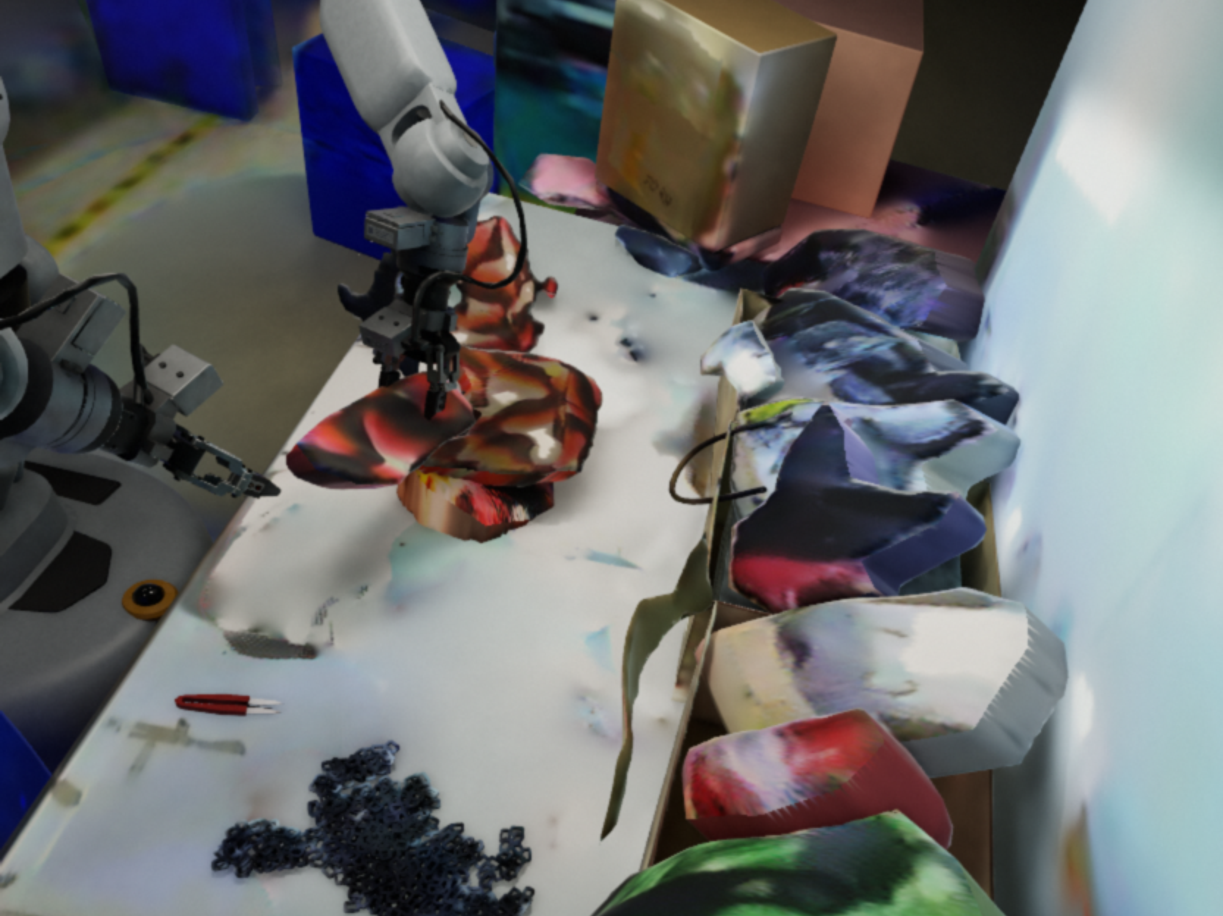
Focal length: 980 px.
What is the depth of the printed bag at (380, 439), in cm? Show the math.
Physical size ≈ 21.3 cm
Edges: (307, 481), (462, 395)
Apparent size = √((462 - 307)² + (481 - 395)²) = 177 px
Depth = focal length × physical size / apparent size = 980 × 21.3 / 177 = 117.9 cm
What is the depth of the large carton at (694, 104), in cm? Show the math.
Physical size ≈ 37.1 cm
Edges: (606, 78), (808, 138)
Apparent size = √((808 - 606)² + (138 - 78)²) = 211 px
Depth = focal length × physical size / apparent size = 980 × 37.1 / 211 = 172.3 cm
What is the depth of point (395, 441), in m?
1.130
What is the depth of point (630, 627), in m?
0.874
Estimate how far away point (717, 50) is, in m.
1.561
